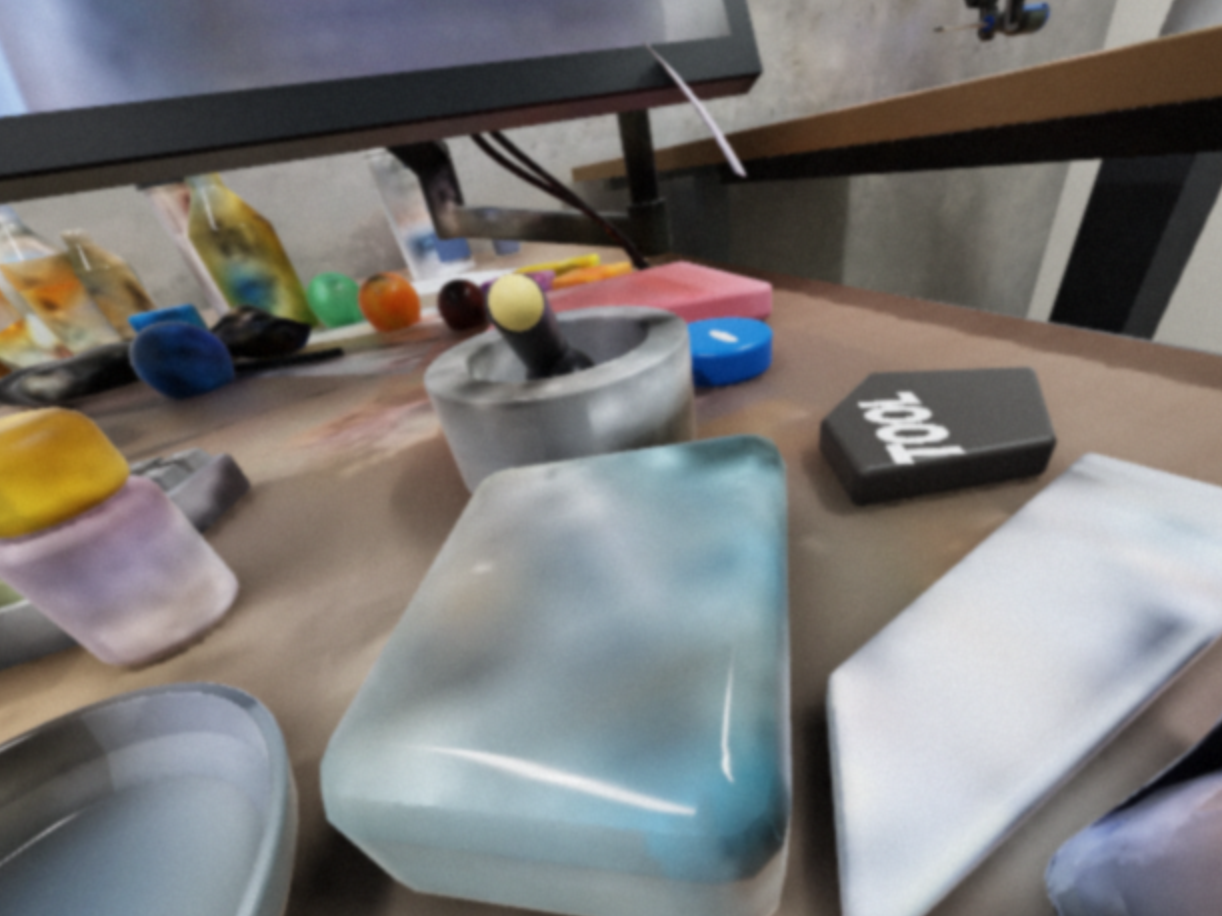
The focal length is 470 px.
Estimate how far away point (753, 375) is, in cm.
24.9
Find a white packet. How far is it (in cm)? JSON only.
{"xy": [915, 711], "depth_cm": 8.9}
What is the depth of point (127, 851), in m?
0.096
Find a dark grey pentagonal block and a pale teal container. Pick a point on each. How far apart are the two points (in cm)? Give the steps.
Dark grey pentagonal block: pixel (939, 433), depth ≈ 15.8 cm
Pale teal container: pixel (525, 697), depth ≈ 7.2 cm
Gap across the image ≈ 12.9 cm
Depth gap = 15.8 − 7.2 = 8.6 cm
Distance = √(gap across the image² + depth gap²) = √(12.9² + 8.6²) = 15.5 cm
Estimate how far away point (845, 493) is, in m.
0.164
